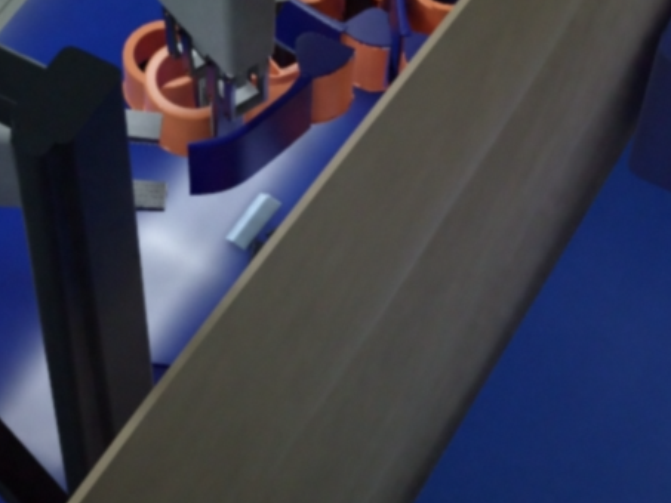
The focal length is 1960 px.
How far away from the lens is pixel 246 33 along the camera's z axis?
4.291 ft

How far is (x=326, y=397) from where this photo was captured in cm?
110.9

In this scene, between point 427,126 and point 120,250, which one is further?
point 427,126

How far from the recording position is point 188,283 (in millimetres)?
1624

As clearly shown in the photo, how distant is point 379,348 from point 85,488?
1.417ft

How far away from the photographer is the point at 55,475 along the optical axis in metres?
1.524

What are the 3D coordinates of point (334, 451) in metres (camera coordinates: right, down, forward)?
(-0.001, 0.122, 1.190)

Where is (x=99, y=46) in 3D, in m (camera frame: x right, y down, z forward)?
(-0.212, -0.184, 1.758)

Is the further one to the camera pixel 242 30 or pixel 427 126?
pixel 242 30

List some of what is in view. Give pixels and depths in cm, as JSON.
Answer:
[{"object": "serrated tape dispenser blade", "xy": [262, 212], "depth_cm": 165.9}]

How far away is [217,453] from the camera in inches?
36.56

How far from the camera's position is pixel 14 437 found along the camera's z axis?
98.2 cm

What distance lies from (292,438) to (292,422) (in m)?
0.031

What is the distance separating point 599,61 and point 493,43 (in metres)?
0.454

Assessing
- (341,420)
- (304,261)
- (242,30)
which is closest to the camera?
(304,261)

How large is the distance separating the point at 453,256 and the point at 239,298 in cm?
44.0

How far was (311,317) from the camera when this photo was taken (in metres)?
0.952

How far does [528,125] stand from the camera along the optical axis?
1274 millimetres
